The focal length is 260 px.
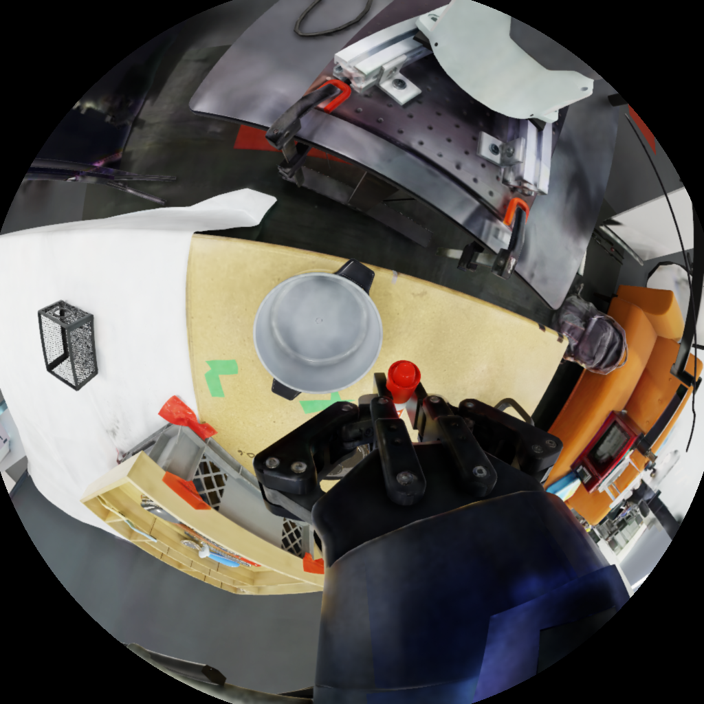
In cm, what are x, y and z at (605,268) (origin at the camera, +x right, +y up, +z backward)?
(167.4, 55.2, -103.2)

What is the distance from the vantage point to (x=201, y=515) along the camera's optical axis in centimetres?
24.4

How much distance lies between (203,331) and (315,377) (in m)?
0.154

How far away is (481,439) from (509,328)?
0.883 ft

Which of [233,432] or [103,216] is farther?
[103,216]

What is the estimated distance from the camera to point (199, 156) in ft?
2.266

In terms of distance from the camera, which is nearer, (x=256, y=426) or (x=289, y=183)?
(x=256, y=426)

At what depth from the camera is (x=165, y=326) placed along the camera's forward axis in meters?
0.264

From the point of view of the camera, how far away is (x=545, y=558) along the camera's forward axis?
22mm

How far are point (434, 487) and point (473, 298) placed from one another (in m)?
0.288

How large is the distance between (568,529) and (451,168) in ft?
1.004

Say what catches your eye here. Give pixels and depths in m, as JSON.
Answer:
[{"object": "grey pot", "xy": [309, 329], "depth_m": 0.293}, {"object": "black mesh basket", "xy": [62, 358], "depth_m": 0.244}]

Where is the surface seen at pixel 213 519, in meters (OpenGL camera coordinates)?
(-0.185, -0.224, -0.256)

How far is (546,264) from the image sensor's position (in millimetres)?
277

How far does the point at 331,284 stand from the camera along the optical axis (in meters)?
0.274

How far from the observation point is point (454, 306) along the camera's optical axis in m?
0.301

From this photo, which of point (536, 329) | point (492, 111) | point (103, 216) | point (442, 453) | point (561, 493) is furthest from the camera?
point (561, 493)

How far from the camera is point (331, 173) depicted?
80.1 cm
